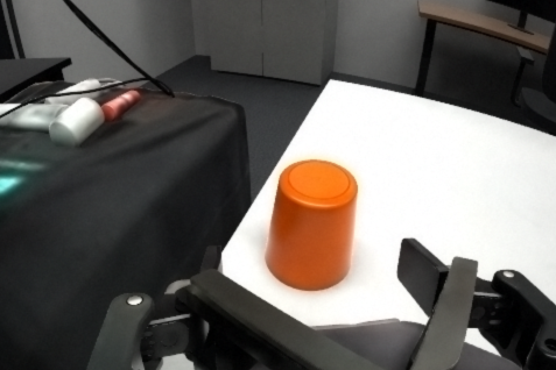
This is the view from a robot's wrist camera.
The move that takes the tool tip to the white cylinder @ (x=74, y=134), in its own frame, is twenty-two centimetres left, four centimetres up and nineteen centimetres forward.
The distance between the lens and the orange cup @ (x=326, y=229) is twenty-four centimetres.
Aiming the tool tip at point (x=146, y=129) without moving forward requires fourteen centimetres left and four centimetres up.
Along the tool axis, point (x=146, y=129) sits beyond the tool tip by twenty-two centimetres.
